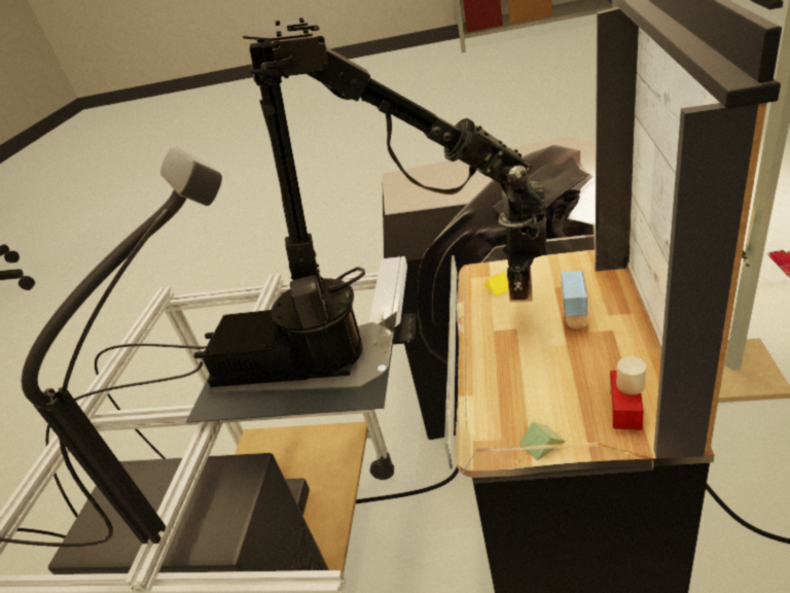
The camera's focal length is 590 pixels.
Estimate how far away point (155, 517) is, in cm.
60.8
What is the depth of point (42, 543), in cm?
62.0
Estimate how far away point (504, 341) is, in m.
0.773
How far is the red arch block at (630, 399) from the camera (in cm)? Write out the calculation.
Real size ≈ 2.9 cm
Opposite edges: (612, 401), (641, 399)
Size in the image = √((641 - 612)² + (401 - 399)²) = 29 px
Distance = focal length × real size / size in the image = 590 × 2.9 / 29 = 59.0 cm
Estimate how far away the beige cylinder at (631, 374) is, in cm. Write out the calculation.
Real size ≈ 4.0 cm
Opposite edges: (630, 394), (632, 356)
Size in the image = √((632 - 630)² + (394 - 356)²) = 38 px
Distance = focal length × real size / size in the image = 590 × 4.0 / 38 = 62.1 cm
